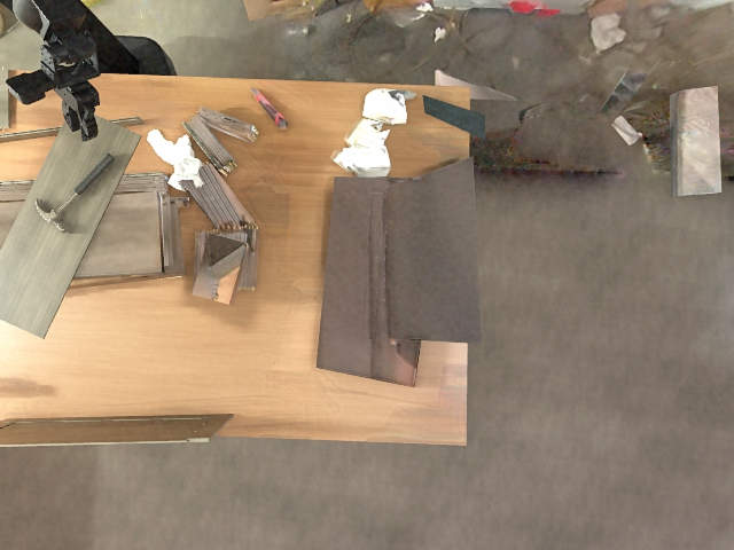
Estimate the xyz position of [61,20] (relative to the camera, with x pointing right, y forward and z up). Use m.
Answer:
(-0.590, 0.831, 0.492)

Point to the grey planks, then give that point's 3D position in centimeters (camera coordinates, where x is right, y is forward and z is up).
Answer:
(216,189), at (-50.9, 145.2, 28.8)

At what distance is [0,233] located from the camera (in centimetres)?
125.1

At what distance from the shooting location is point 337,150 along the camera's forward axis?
152.9 centimetres

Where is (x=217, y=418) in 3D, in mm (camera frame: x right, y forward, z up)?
(-496, 1427, -477)

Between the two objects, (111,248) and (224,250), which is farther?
(224,250)

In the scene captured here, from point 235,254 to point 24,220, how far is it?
1.948ft

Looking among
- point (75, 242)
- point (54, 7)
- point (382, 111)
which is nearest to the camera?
point (54, 7)

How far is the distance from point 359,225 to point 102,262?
0.79 meters

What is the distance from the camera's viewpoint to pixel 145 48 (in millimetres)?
2152

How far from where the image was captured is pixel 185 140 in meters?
1.50

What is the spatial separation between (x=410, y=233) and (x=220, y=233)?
640 mm

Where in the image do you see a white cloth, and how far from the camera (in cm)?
[184,165], 142.6 cm

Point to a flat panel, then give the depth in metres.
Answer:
(49,261), 1.245 metres

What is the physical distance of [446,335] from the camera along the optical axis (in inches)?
56.99

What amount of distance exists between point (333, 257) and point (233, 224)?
0.36 metres

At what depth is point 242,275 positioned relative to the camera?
1.44m

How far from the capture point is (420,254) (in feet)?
4.76

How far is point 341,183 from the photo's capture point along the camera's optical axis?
1.47 meters

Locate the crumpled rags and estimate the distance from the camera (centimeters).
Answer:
[364,146], 145.3 centimeters
